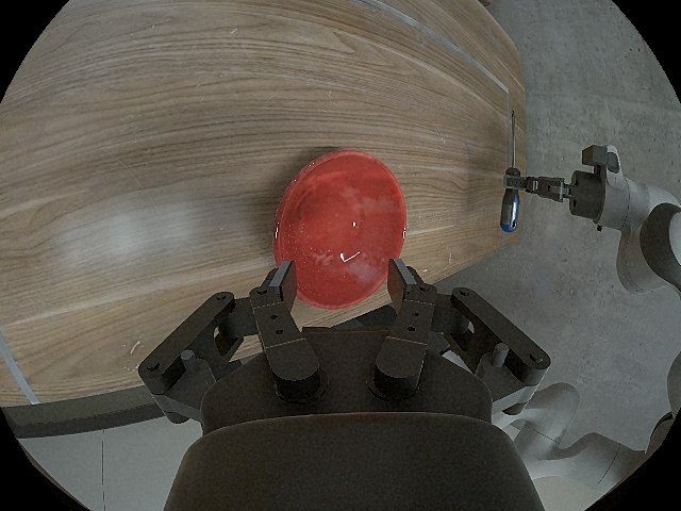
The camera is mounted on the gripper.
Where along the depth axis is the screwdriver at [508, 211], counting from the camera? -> 14.3 in
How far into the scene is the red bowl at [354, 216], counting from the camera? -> 12.4 in
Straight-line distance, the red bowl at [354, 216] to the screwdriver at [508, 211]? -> 10.6 in
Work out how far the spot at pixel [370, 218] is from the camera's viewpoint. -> 12.3 in
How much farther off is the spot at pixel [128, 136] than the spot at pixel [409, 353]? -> 3.5 in
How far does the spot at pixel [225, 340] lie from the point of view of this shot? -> 4.2 in
